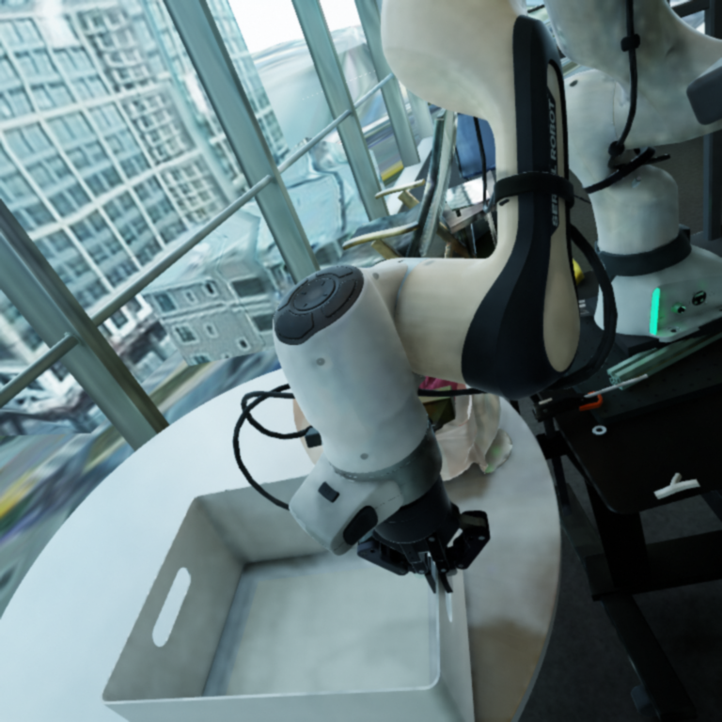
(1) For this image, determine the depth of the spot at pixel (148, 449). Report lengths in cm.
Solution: ~121.3 cm
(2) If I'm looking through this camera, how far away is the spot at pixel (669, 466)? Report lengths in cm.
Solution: ~65.5 cm
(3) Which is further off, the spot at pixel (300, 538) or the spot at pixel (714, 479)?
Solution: the spot at pixel (300, 538)
